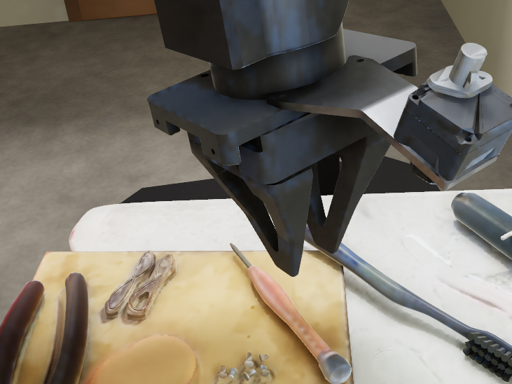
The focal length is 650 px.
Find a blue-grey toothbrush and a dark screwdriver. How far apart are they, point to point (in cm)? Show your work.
Blue-grey toothbrush: pixel (485, 353), depth ≈ 32.1 cm
Dark screwdriver: pixel (468, 203), depth ≈ 40.0 cm
Gap in the image plane ≈ 7.6 cm
Depth gap = 40.0 − 32.1 = 7.9 cm
Straight-line distance = √(gap in the image plane² + depth gap²) = √(7.6² + 7.9²) = 11.0 cm
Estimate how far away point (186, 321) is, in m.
0.367
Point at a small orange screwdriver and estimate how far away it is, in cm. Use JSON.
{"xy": [270, 291], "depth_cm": 36.0}
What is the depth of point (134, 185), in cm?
173.7
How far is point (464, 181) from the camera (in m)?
1.557
